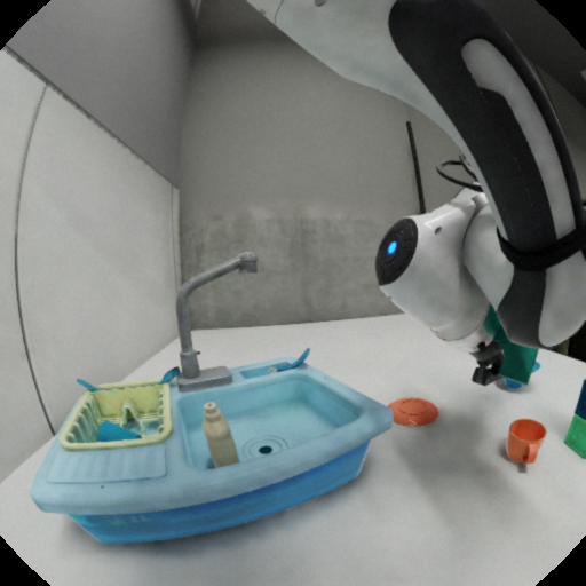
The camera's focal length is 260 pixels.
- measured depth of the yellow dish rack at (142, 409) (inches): 13
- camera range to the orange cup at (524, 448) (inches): 8
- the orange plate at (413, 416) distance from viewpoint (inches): 15
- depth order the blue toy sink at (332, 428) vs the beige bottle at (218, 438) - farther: blue toy sink
